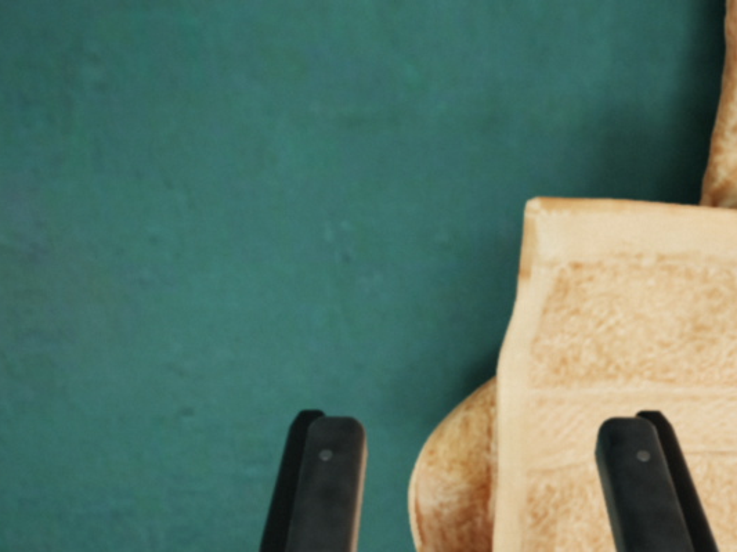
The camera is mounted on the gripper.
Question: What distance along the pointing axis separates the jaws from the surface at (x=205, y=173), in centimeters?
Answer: 12.4 centimeters

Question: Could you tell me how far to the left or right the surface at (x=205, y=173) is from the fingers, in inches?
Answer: 3.1 inches to the left

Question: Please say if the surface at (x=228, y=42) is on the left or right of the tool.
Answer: left

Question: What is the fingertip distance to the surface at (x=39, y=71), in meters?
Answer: 0.175 meters

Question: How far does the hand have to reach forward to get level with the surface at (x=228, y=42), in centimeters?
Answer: 12.6 centimeters

